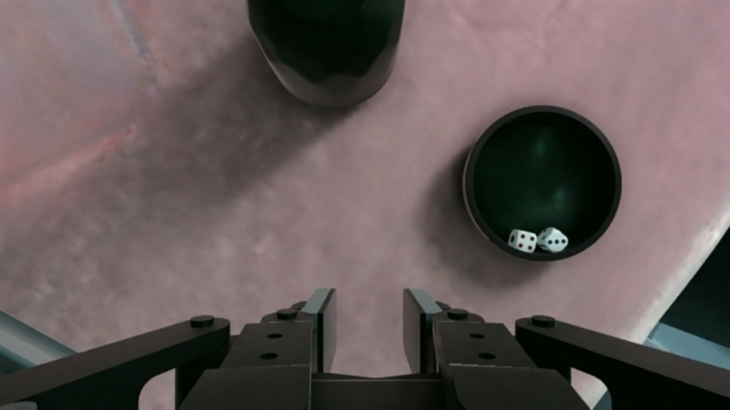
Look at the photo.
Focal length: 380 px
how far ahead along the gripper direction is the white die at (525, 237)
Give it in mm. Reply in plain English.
Along the gripper's pointing direction, the white die at (525, 237) lies ahead of the fingertips by 74 mm.
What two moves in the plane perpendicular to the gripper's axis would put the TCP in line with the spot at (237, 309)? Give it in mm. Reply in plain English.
In the gripper's frame, pointing the fingers straight at the spot at (237, 309) calls for a shift of 75 mm to the left and 18 mm down.
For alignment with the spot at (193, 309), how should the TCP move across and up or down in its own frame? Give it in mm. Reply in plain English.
Aligning the claw with the spot at (193, 309) in the gripper's own frame takes 99 mm to the left and 18 mm down.
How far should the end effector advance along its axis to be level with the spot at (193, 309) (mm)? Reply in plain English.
In the gripper's forward direction, the gap from the tips to the spot at (193, 309) measures 87 mm.
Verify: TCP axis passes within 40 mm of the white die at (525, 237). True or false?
false
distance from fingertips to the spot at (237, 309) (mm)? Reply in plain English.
Measured from the fingertips, the spot at (237, 309) is 117 mm away.
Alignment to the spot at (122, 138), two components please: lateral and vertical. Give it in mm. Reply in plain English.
Aligning the claw with the spot at (122, 138) in the tool frame takes 141 mm to the left and 80 mm up.
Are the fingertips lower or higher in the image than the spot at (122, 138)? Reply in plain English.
The fingertips are lower in the image.
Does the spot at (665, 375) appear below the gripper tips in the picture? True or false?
True.
